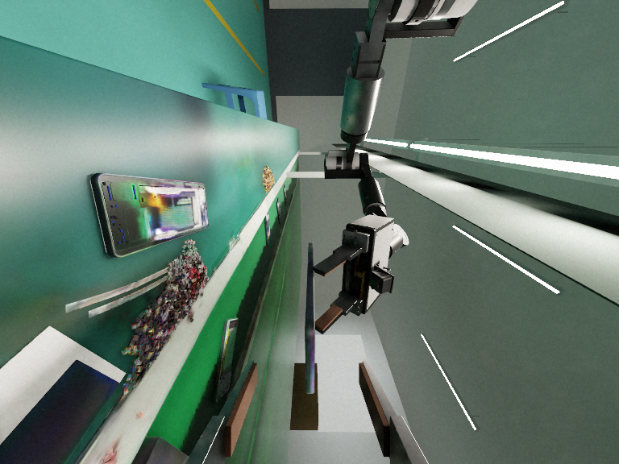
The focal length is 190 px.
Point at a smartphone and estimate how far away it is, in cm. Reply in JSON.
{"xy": [308, 345], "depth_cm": 14.1}
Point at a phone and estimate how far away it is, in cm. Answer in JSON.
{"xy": [226, 371], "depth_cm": 46.4}
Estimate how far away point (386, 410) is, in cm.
9.9
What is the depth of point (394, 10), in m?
0.330
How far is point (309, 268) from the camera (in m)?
0.213
